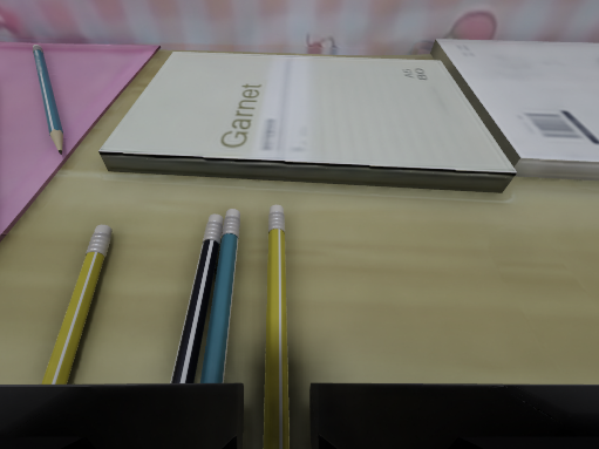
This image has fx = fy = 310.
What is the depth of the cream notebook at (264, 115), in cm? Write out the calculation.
Actual size ≈ 20.8 cm
Opposite edges: (130, 108), (486, 127)
Size in pixels = √((486 - 130)² + (127 - 108)²) = 357 px
Depth = focal length × actual size / size in pixels = 310 × 20.8 / 357 = 18.1 cm
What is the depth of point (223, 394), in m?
0.054
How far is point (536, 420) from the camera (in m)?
0.016
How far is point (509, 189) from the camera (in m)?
0.163
